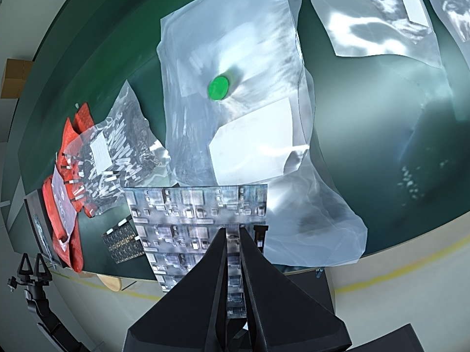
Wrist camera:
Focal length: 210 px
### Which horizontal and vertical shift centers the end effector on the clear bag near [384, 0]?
0.173 m right / 0.183 m up

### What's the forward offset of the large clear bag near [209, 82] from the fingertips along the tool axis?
Approximately 0.124 m

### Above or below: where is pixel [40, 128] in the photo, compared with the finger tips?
Above

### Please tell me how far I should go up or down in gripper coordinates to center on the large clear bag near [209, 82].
0.070 m up

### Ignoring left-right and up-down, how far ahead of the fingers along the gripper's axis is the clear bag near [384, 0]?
Approximately 0.123 m

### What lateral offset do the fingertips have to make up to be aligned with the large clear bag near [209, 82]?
0.019 m left

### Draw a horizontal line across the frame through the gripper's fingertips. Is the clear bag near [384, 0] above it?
Yes

